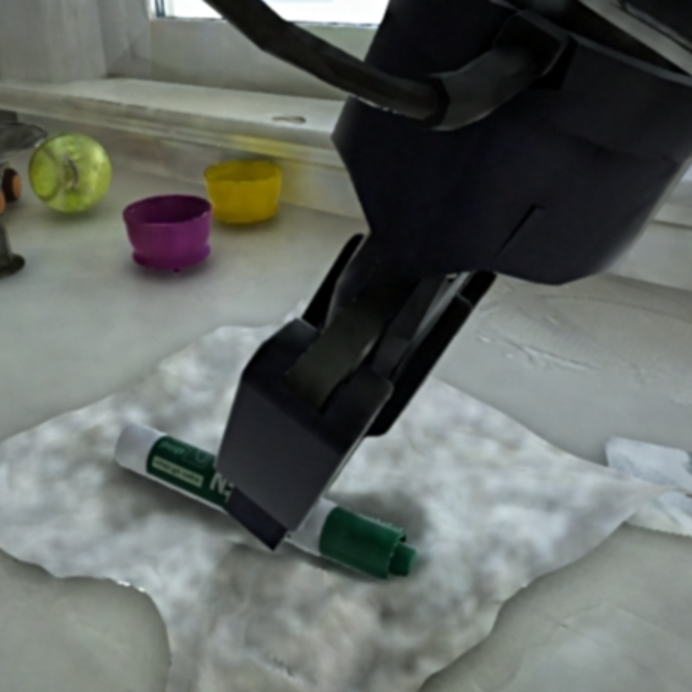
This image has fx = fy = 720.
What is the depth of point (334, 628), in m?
0.206
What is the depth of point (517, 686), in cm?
20.4
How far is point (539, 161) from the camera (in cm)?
13.7
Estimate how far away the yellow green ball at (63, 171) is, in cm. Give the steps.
Real size ≈ 6.3 cm
Edges: (28, 171), (110, 171)
Size in pixels = 110 - 28 = 82 px
Distance from the camera = focal length × real size / size in pixels = 720 × 6.3 / 82 = 55.3 cm
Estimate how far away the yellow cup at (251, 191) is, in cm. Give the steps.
Real size ≈ 5.3 cm
Edges: (207, 191), (279, 191)
Size in pixels = 279 - 207 = 72 px
Distance from the camera = focal length × real size / size in pixels = 720 × 5.3 / 72 = 53.0 cm
